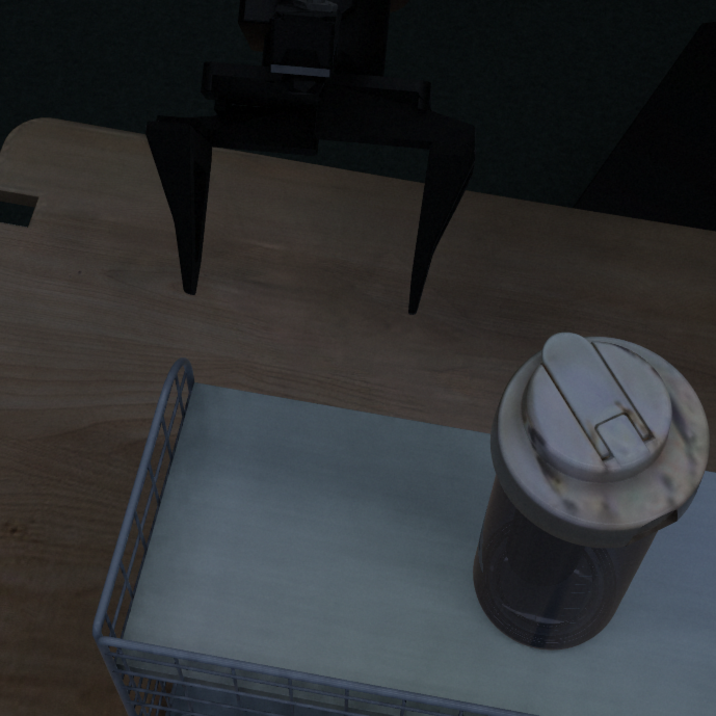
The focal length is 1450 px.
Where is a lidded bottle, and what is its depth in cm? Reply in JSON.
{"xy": [568, 442], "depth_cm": 53.5}
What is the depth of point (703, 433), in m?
0.551
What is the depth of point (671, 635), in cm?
68.6
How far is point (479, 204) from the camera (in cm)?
105.7
